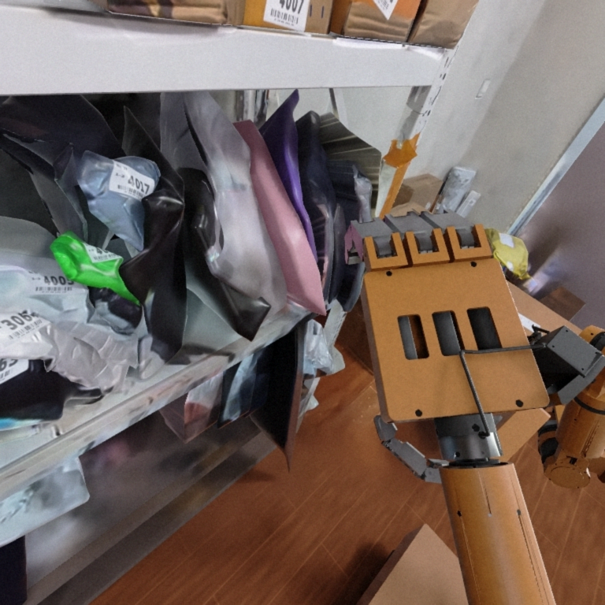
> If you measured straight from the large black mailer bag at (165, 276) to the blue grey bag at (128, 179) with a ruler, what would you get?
roughly 0.167m
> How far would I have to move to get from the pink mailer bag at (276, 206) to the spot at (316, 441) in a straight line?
roughly 1.309m
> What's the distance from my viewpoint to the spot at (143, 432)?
roughly 1.082m
